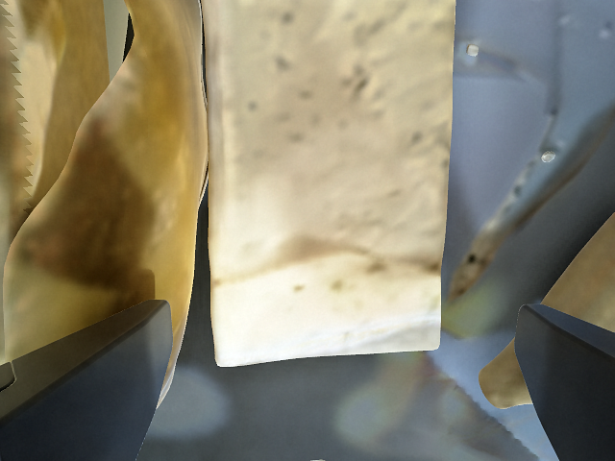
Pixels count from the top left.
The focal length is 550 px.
> How close are the fingertips to the cheese block @ <342, 109>, distance-wise in m?
0.045
> How close are the fingertips to the surface at <345, 96>, distance-wise in m?
0.047
> How close are the fingertips to the surface at <209, 154>, distance-wise in m?
0.047
> How close are the fingertips to the surface at <268, 279>, distance-wise in m?
0.024
